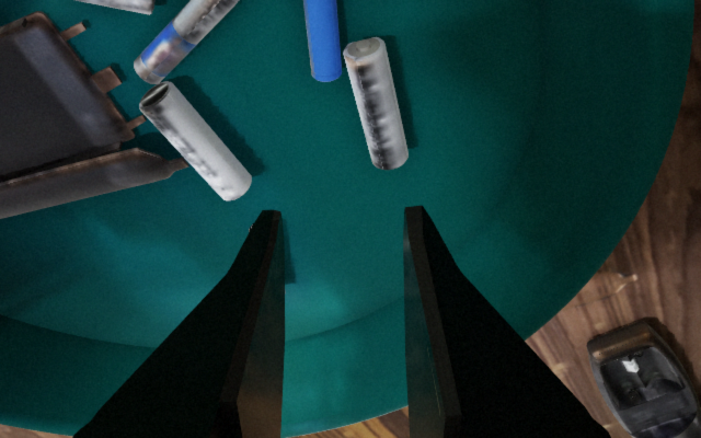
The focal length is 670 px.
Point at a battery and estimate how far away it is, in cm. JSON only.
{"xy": [370, 53], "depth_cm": 21.5}
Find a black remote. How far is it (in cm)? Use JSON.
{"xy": [640, 364], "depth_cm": 39.9}
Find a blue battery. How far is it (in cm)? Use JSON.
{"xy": [326, 70], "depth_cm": 21.9}
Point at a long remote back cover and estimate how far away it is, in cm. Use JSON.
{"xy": [123, 173], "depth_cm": 24.4}
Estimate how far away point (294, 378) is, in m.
0.341
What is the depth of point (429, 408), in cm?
12.4
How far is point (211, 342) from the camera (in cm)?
12.1
